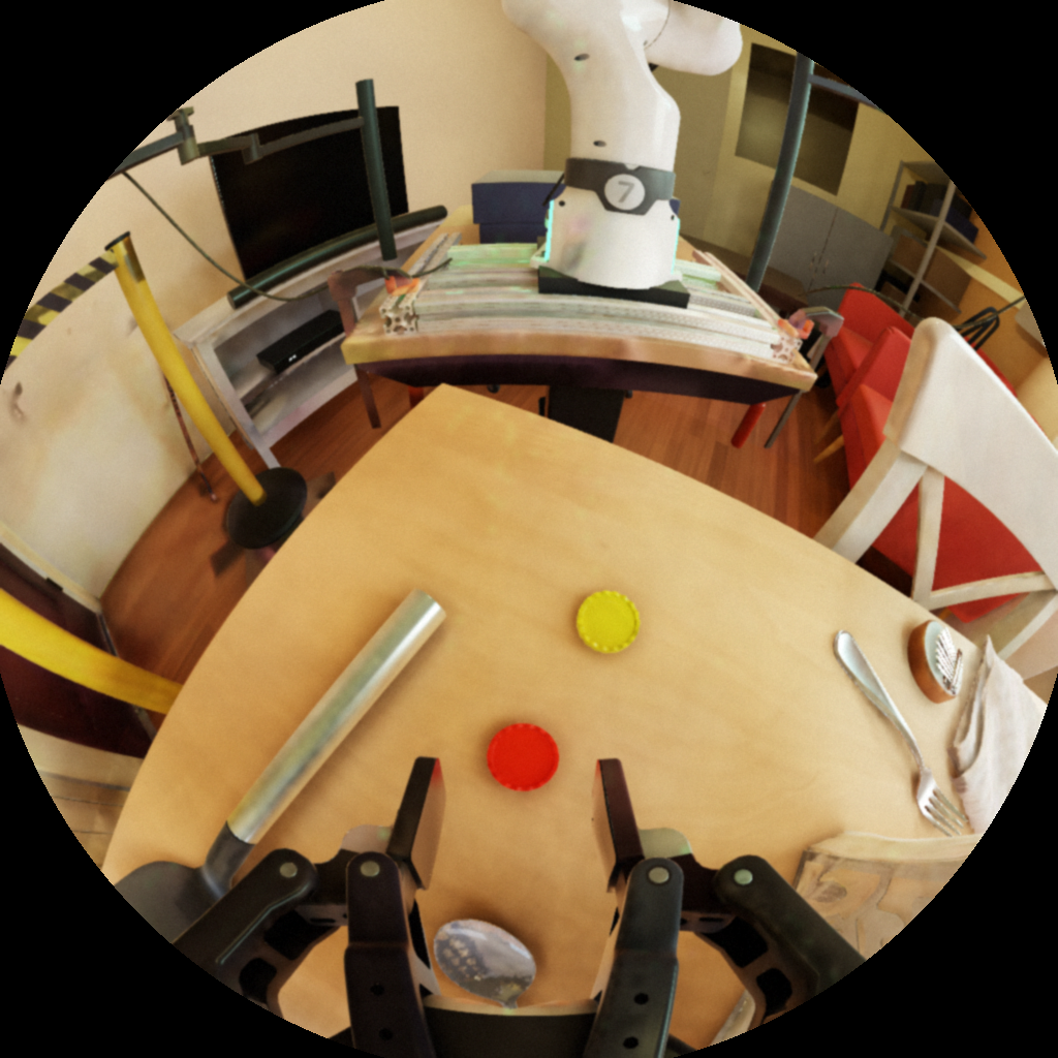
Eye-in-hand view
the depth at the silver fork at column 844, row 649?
The z-distance from the camera to the silver fork at column 844, row 649 is 16.9 cm.
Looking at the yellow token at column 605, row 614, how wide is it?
The estimated width of the yellow token at column 605, row 614 is 3.2 cm.
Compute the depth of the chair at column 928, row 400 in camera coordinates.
Seen from the camera, the chair at column 928, row 400 lies at a depth of 13.0 cm.
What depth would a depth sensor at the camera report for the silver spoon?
Relative to the camera, the silver spoon sits at a depth of 8.8 cm.
